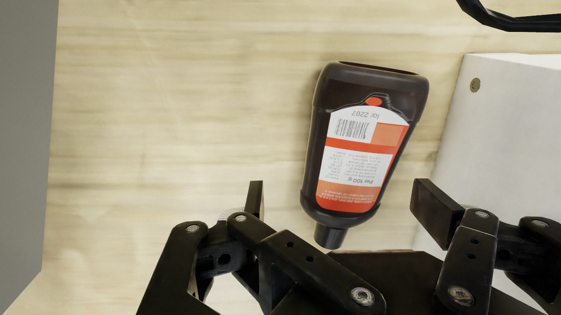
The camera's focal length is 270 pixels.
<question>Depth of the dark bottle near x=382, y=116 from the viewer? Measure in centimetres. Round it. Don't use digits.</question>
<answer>Nineteen centimetres.</answer>
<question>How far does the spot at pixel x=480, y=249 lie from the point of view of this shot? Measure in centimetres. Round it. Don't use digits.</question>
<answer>Nine centimetres.</answer>
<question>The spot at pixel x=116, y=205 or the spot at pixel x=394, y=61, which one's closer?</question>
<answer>The spot at pixel x=394, y=61.</answer>
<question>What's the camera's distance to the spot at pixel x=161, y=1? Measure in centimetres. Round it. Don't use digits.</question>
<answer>Eighteen centimetres.</answer>
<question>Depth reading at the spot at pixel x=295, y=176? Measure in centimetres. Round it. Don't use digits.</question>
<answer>Twenty-five centimetres.</answer>
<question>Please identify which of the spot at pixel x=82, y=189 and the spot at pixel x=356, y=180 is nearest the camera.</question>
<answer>The spot at pixel x=356, y=180.</answer>
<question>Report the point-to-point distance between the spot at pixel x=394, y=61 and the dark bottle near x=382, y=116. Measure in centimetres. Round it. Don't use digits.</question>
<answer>Five centimetres.</answer>
